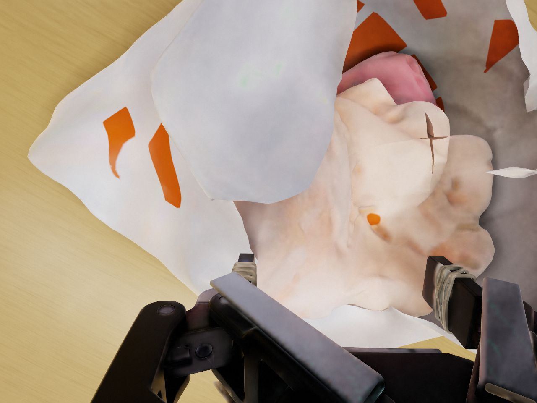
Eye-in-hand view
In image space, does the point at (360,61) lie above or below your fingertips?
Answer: The point at (360,61) appears above the fingertips in the image.
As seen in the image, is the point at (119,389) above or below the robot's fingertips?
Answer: In the image, the point at (119,389) is below the robot's fingertips.
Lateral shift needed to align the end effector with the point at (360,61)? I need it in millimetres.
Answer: The lateral move that lines the hand up with the point at (360,61) is 44mm right.
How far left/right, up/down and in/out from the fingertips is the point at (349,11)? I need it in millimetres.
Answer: Measured from the fingertips in the gripper frame, the point at (349,11) lies 4mm right, 118mm up and 19mm forward.
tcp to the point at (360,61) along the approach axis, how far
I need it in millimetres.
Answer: The point at (360,61) lies ahead of the gripper tips, along the gripper axis, by 151mm.
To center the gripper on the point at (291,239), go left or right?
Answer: The point at (291,239) lies to the gripper's left.
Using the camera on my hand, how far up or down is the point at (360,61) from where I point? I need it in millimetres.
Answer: In the tool frame, the up-or-down offset from the tool line to the point at (360,61) is 115mm up.
